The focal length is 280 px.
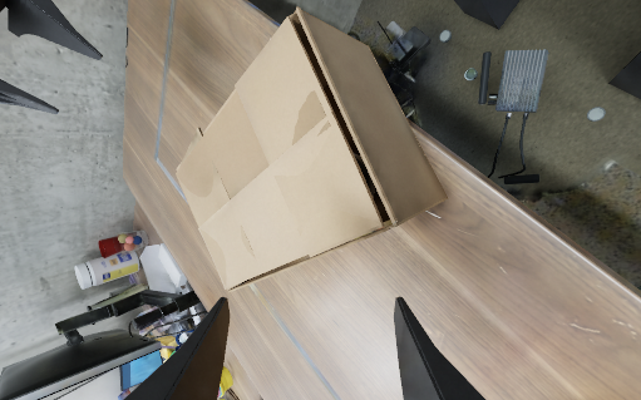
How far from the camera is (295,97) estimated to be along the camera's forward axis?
0.866 ft

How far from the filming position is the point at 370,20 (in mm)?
1242

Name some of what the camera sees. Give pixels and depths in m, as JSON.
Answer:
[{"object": "clear cup", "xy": [131, 238], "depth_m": 1.103}, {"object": "monitor", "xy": [50, 371], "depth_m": 0.813}, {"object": "brown cardboard box", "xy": [252, 178], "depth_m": 0.329}]

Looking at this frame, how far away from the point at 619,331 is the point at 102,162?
1269 mm

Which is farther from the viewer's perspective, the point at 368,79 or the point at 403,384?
the point at 368,79

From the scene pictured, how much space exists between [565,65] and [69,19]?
4.465ft

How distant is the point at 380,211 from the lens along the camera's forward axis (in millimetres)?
376

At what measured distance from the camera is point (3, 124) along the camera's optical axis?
0.745m

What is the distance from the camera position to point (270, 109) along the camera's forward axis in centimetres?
28.8

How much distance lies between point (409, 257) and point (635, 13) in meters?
1.015

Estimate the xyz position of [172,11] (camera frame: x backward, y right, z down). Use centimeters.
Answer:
(-62.3, -31.4, -39.8)

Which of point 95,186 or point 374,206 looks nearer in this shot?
point 374,206

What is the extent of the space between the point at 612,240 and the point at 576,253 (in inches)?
35.88

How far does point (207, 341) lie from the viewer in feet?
0.338

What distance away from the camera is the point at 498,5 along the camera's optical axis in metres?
0.835

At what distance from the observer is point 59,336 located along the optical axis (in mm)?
1422

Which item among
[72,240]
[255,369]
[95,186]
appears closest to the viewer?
[255,369]

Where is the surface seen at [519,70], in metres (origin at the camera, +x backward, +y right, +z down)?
(-0.658, 0.464, -0.297)
